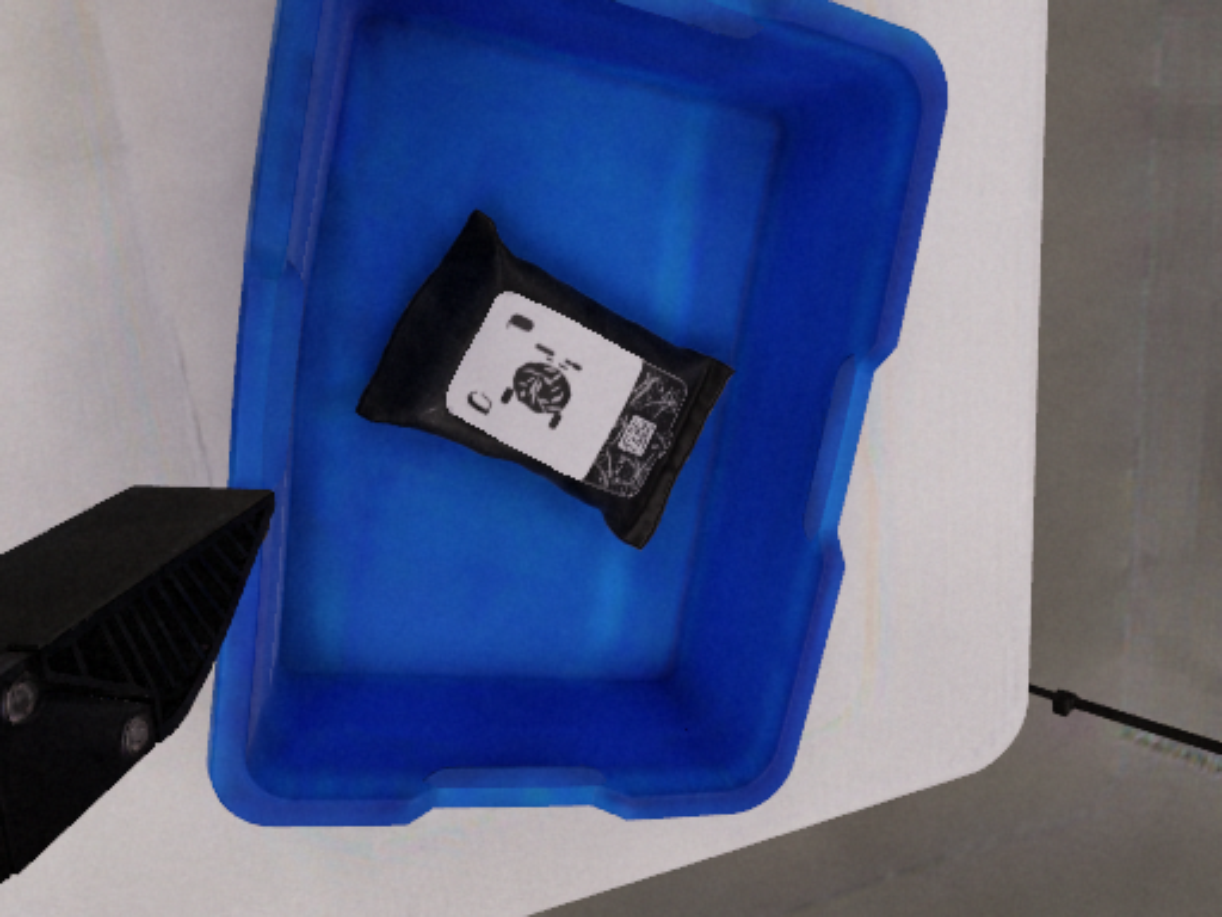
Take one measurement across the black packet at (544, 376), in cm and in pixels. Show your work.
True span ≈ 13.2 cm
Edges: (406, 306), (692, 451)
Apparent span = √((692 − 406)² + (451 − 306)²) = 321 px
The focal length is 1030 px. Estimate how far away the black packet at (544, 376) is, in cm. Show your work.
Distance = focal length × true span / apparent span = 1030 × 13.2 / 321 = 42.4 cm
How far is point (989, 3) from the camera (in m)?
0.468
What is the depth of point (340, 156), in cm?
39.0
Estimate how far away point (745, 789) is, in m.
0.433
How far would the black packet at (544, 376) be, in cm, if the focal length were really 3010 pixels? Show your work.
Distance = focal length × true span / apparent span = 3010 × 13.2 / 321 = 123.8 cm
